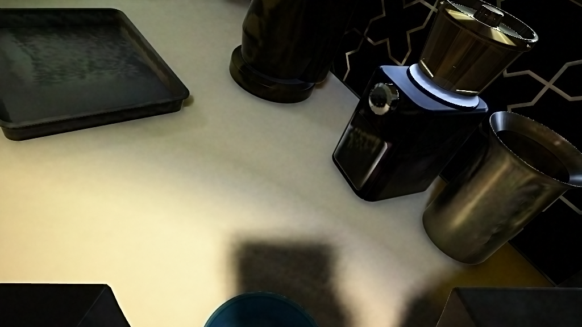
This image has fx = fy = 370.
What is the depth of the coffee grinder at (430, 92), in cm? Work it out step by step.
Real size ≈ 28.7 cm
Opposite edges: (352, 189), (498, 8)
Size in the image = √((498 - 352)² + (189 - 8)²) = 233 px
Distance = focal length · real size / size in the image = 370 · 28.7 / 233 = 45.6 cm
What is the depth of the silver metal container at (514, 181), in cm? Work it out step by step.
Real size ≈ 20.9 cm
Opposite edges: (459, 261), (551, 130)
Size in the image = √((551 - 459)² + (261 - 130)²) = 160 px
Distance = focal length · real size / size in the image = 370 · 20.9 / 160 = 48.3 cm
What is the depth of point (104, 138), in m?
0.491
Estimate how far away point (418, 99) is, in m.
0.461
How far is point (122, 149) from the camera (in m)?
0.486
